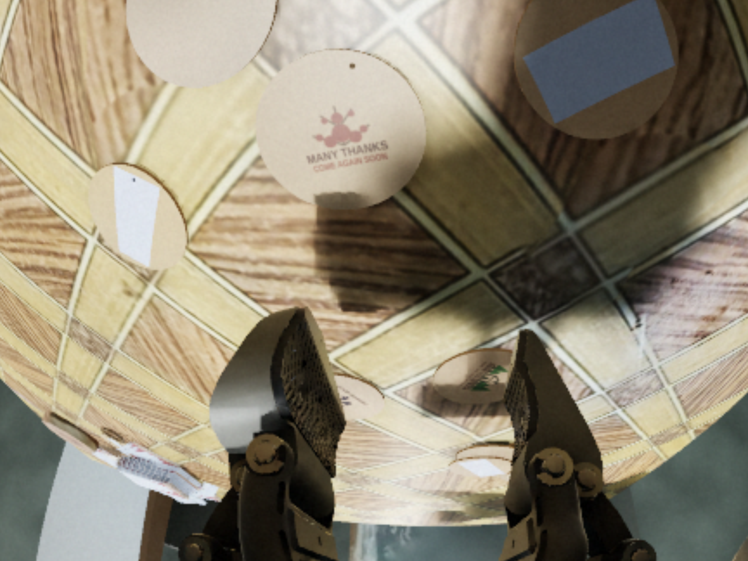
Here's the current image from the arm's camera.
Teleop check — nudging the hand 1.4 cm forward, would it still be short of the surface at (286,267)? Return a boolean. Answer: True
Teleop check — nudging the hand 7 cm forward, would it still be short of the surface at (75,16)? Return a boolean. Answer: False
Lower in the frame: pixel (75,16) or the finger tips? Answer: The finger tips
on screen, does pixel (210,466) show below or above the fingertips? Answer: Below
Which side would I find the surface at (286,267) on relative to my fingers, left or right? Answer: Left
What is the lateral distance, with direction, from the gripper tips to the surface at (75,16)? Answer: Left: 4.7 in
